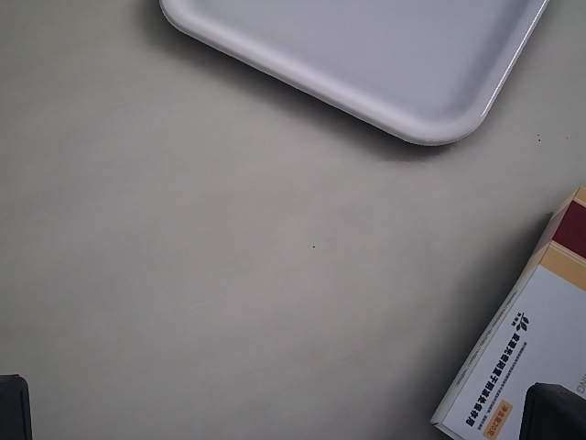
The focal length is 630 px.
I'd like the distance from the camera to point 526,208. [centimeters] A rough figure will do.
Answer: 31
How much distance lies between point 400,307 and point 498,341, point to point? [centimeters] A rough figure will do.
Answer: 5
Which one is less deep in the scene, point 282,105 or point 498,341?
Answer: point 498,341
